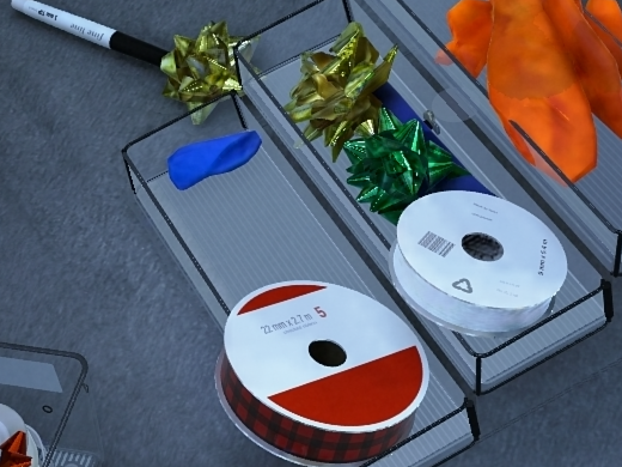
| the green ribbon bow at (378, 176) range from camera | 0.756 metres |
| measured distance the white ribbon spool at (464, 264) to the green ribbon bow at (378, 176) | 0.097 metres |
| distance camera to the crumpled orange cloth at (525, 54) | 0.703 metres |
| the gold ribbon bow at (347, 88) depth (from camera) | 0.761 metres |
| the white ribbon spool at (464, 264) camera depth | 0.676 metres |
